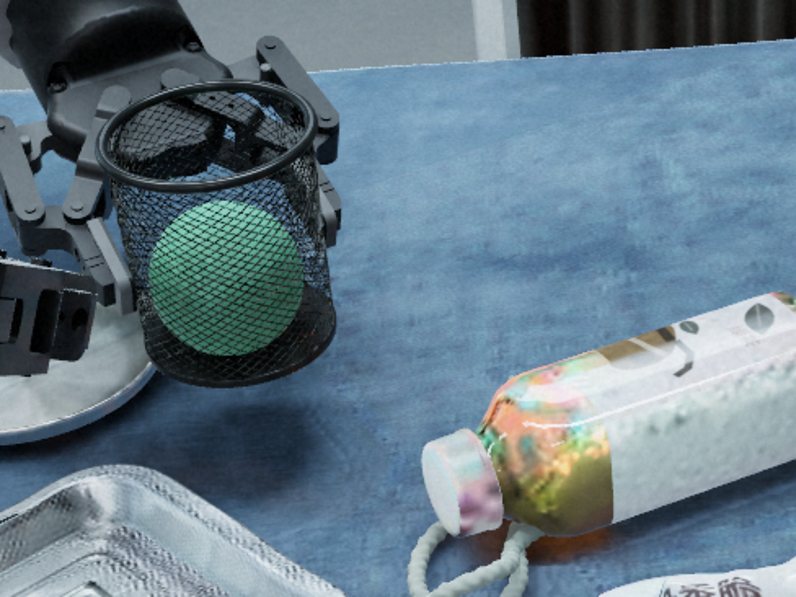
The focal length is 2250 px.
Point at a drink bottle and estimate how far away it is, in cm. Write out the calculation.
Location: (711, 392)
Opposite edges: (640, 334), (694, 494)
Size in the image = sqrt((694 - 640)**2 + (494 - 334)**2) = 169 px
Real size ~ 6.9 cm
Distance from the camera = focal length * real size / size in the image = 2250 * 6.9 / 169 = 91.9 cm
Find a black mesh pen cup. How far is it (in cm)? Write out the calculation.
Location: (312, 330)
Opposite edges: (201, 80), (230, 387)
Size in the image = sqrt((230 - 201)**2 + (387 - 80)**2) = 308 px
Real size ~ 12.8 cm
Distance from the camera = focal length * real size / size in the image = 2250 * 12.8 / 308 = 93.5 cm
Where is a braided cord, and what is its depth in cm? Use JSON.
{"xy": [519, 537], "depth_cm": 89.7}
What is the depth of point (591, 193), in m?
1.146
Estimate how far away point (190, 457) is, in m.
0.986
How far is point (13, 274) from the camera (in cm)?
47.3
